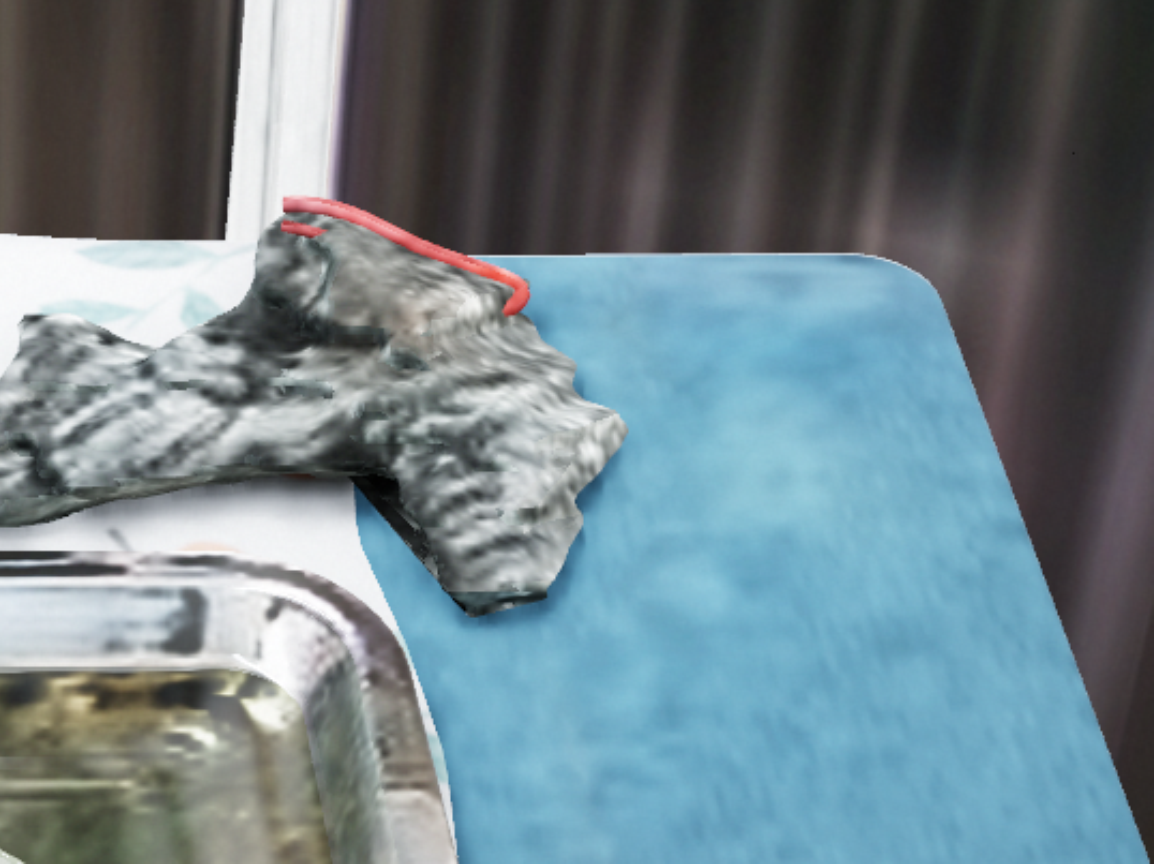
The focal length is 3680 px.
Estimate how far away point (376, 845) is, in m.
0.731
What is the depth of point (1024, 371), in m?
1.186
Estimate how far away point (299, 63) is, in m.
1.196
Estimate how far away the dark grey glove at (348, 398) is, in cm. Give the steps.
Actual size: about 14.3 cm
Edge pixels: (19, 342), (621, 445)
Apparent size = sqrt((621 - 19)^2 + (445 - 342)^2) = 611 px
Depth = focal length * actual size / apparent size = 3680 * 14.3 / 611 = 86.1 cm
